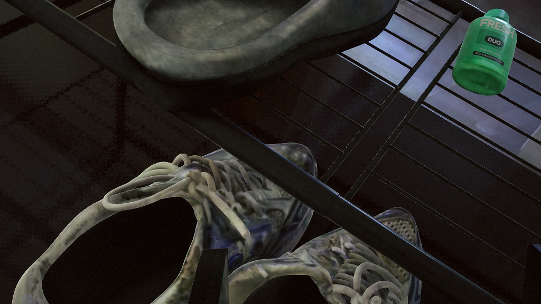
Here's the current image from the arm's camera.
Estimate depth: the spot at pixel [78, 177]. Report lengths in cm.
Approximately 44.9 cm
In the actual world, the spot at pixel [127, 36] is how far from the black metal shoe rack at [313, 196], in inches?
Approximately 5.2 in
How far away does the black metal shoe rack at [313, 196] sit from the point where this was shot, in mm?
Approximately 303 mm
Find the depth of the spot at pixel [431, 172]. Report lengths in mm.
Approximately 343 mm
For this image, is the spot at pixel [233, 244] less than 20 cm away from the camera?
No
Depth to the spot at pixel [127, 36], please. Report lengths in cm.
Approximately 29.2 cm
